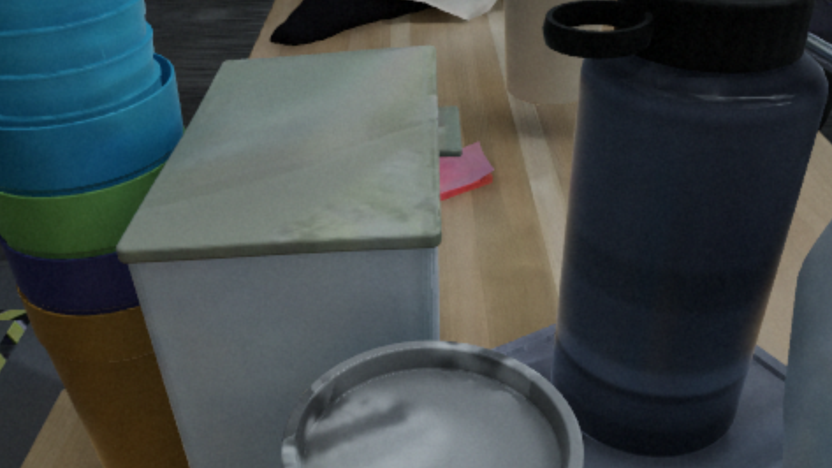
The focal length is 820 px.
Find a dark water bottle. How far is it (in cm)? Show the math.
Location: (665, 224)
Edge pixels: (564, 238), (780, 259)
Span in pixels = sqrt((780 - 564)**2 + (259 - 238)**2) = 217 px
Physical span ~ 8.4 cm
Depth = focal length * physical span / span in pixels = 820 * 8.4 / 217 = 31.7 cm
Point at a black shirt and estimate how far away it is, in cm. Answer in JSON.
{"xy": [352, 4], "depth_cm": 108.3}
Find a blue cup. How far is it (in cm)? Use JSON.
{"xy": [132, 150], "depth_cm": 32.1}
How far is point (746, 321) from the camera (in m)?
0.333
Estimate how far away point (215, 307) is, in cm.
27.8
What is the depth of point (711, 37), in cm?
27.4
